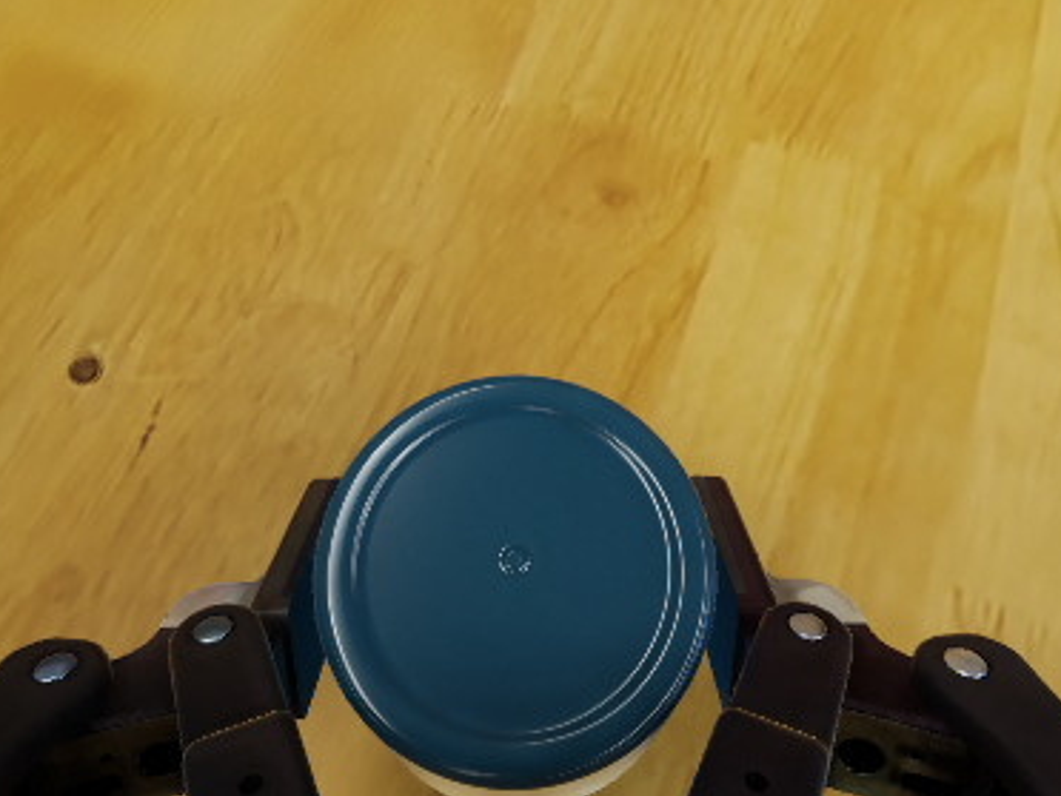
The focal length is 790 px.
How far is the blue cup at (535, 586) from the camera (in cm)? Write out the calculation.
Actual span ≈ 5.3 cm
Endpoints: (314, 586), (715, 586)
Span in the image = 715 − 314 = 401 px
Distance from the camera = focal length × actual span / span in the image = 790 × 5.3 / 401 = 10.4 cm
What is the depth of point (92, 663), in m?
0.10
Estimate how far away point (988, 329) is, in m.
0.21
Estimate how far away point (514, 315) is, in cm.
21.6
